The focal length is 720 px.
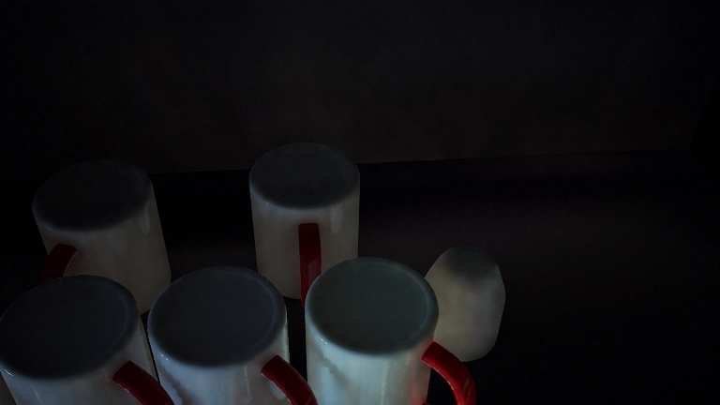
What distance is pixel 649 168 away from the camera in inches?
27.67

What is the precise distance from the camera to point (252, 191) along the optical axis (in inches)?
20.52

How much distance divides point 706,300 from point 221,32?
0.444 m

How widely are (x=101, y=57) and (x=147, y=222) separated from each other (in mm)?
168

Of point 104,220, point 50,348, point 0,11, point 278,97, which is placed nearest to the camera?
point 50,348

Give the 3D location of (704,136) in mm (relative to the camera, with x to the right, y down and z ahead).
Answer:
(334, -64, 701)

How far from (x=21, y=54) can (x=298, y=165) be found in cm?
24.9

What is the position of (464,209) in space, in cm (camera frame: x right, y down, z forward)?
(9.4, 0.6, 65.0)

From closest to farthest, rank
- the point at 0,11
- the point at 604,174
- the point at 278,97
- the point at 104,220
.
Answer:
the point at 104,220 → the point at 0,11 → the point at 278,97 → the point at 604,174

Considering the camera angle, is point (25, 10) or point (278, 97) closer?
point (25, 10)

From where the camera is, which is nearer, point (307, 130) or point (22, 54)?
point (22, 54)

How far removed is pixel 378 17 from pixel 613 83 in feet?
0.767

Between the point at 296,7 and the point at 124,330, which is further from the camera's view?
the point at 296,7

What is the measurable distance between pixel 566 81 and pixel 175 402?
44.0cm

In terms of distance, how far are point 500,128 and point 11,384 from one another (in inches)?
18.33

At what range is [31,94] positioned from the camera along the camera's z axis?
60.9 centimetres

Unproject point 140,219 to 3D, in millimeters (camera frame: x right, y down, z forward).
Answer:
(-153, 12, 503)

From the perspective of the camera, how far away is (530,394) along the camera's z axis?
1.653ft

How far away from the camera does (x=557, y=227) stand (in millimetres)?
635

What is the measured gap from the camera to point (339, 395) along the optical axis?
0.441 metres

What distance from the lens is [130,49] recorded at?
592 millimetres

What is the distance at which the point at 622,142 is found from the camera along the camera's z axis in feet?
2.346

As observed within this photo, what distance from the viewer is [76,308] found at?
433mm
